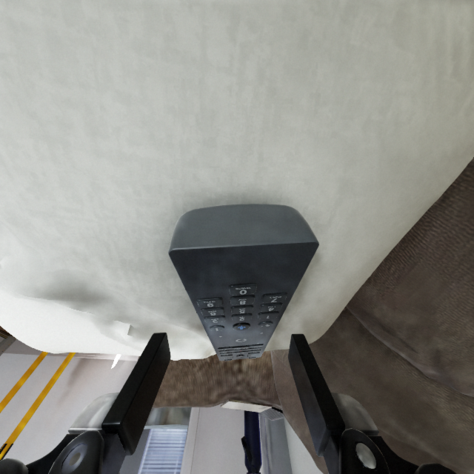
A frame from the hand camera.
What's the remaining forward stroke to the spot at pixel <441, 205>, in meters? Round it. 0.07 meters
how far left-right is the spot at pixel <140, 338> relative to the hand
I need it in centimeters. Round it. 7 centimeters left
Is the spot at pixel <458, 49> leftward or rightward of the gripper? Right
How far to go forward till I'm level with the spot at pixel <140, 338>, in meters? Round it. 0.01 meters
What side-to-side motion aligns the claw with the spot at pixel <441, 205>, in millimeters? 196 millimeters right
